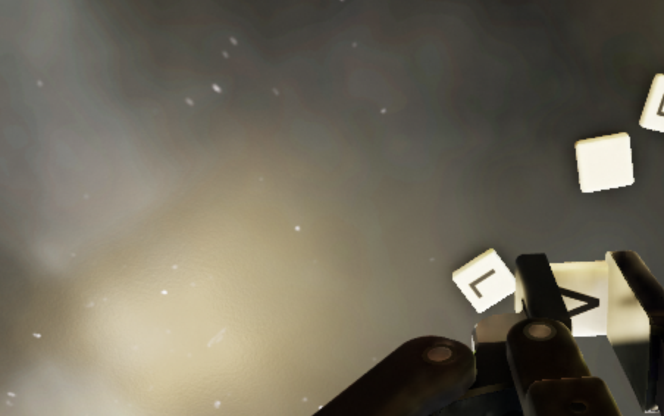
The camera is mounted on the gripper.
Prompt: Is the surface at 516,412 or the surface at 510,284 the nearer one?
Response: surface at 516,412

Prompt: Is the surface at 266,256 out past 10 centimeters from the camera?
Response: Yes

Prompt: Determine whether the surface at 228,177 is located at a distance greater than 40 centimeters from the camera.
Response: No

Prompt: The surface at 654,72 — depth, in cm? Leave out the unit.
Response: 22.5

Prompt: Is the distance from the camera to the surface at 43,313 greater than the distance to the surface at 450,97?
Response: Yes

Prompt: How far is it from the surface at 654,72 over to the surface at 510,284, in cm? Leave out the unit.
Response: 9.1

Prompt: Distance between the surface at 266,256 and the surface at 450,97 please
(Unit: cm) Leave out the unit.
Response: 9.0

